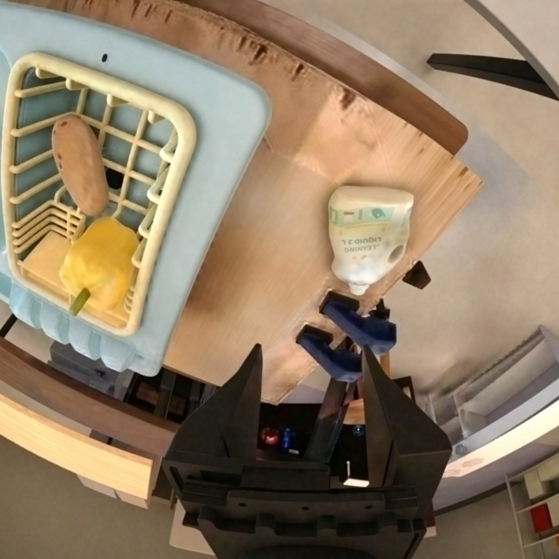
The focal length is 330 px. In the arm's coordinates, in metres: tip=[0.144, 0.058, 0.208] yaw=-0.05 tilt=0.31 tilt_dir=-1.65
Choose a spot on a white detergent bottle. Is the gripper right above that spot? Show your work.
White detergent bottle: pixel (375, 225)
Where the gripper would land: (316, 236)
Error right in the picture ≈ 0.044 m
Error up in the picture ≈ 0.027 m
Picture right, in the arm's axes = (cos(yaw), sin(yaw)) = (cos(-0.05), sin(-0.05)) = (0.999, -0.050)
Picture up, in the arm's axes = (-sin(yaw), cos(yaw)) = (0.050, 0.999)
Move = error right × picture right + error up × picture up = 0.044 × (0.999, -0.050) + 0.027 × (0.050, 0.999) = (0.045, 0.025) m
Goal = tip + move = (0.144, 0.058) + (0.045, 0.025) = (0.189, 0.083) m
Length of the move = √(0.045² + 0.025²) = 0.051 m
Lined up (within 0.02 m)? 0.051 ≥ 0.02, so no
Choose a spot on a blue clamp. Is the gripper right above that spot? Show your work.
Blue clamp: pixel (337, 368)
Where the gripper would land: (316, 236)
Error right in the picture ≈ 0.020 m
Error up in the picture ≈ -0.124 m
Picture right, in the arm's axes = (cos(yaw), sin(yaw)) = (cos(-0.05), sin(-0.05)) = (0.999, -0.050)
Picture up, in the arm's axes = (-sin(yaw), cos(yaw)) = (0.050, 0.999)
Move = error right × picture right + error up × picture up = 0.020 × (0.999, -0.050) + (-0.124) × (0.050, 0.999) = (0.014, -0.125) m
Goal = tip + move = (0.144, 0.058) + (0.014, -0.125) = (0.158, -0.067) m
Length of the move = √(0.014² + (-0.125)²) = 0.126 m
Lined up (within 0.02 m)? 0.126 ≥ 0.02, so no
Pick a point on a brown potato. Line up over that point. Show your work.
Brown potato: pixel (70, 148)
Where the gripper would land: (316, 236)
Error right in the picture ≈ -0.151 m
Error up in the picture ≈ 0.111 m
Picture right, in the arm's axes = (cos(yaw), sin(yaw)) = (cos(-0.05), sin(-0.05)) = (0.999, -0.050)
Picture up, in the arm's axes = (-sin(yaw), cos(yaw)) = (0.050, 0.999)
Move = error right × picture right + error up × picture up = -0.151 × (0.999, -0.050) + 0.111 × (0.050, 0.999) = (-0.145, 0.118) m
Goal = tip + move = (0.144, 0.058) + (-0.145, 0.118) = (-0.001, 0.176) m
Length of the move = √((-0.145)² + 0.118²) = 0.187 m
Lined up before the move (within 0.02 m)? 0.187 ≥ 0.02, so no
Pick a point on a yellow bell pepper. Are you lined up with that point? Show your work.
Yellow bell pepper: pixel (103, 244)
Where the gripper would land: (316, 236)
Error right in the picture ≈ -0.135 m
Error up in the picture ≈ 0.046 m, ignoring height (the point only appears below the landing spot because of the viewpoint)
Picture right, in the arm's axes = (cos(yaw), sin(yaw)) = (cos(-0.05), sin(-0.05)) = (0.999, -0.050)
Picture up, in the arm's axes = (-sin(yaw), cos(yaw)) = (0.050, 0.999)
Move = error right × picture right + error up × picture up = -0.135 × (0.999, -0.050) + 0.046 × (0.050, 0.999) = (-0.133, 0.053) m
Goal = tip + move = (0.144, 0.058) + (-0.133, 0.053) = (0.011, 0.111) m
Length of the move = √((-0.133)² + 0.053²) = 0.143 m
Lined up (within 0.02 m)? 0.143 ≥ 0.02, so no
